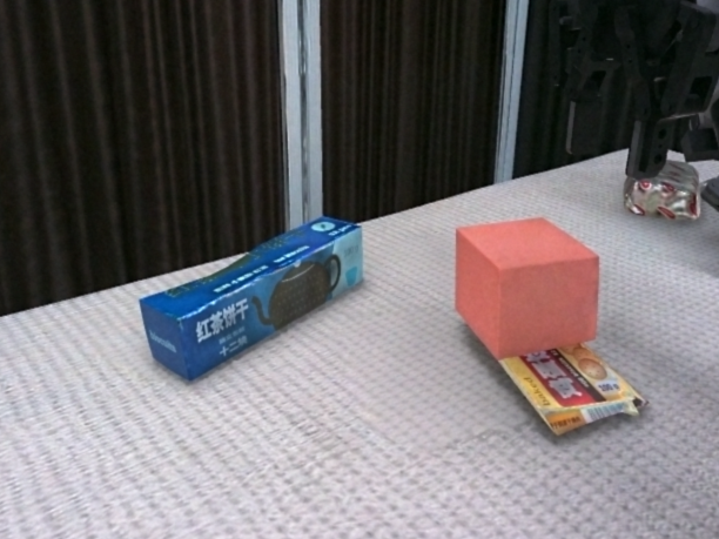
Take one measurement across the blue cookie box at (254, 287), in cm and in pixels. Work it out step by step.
Physical span ~ 6.6 cm
Opposite edges: (241, 257), (275, 332)
Span in pixels = sqrt((275 - 241)**2 + (332 - 257)**2) = 82 px
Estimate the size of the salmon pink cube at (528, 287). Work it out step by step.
Physical span ~ 10.6 cm
Opposite edges: (454, 296), (599, 279)
Span in pixels = sqrt((599 - 454)**2 + (296 - 279)**2) = 146 px
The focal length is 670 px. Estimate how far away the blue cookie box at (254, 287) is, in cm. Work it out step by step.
Depth = focal length * physical span / span in pixels = 670 * 6.6 / 82 = 53.9 cm
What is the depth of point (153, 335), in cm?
47.5
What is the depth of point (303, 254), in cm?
54.4
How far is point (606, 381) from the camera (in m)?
0.44
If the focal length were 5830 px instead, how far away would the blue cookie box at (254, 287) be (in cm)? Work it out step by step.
Depth = focal length * physical span / span in pixels = 5830 * 6.6 / 82 = 469.2 cm
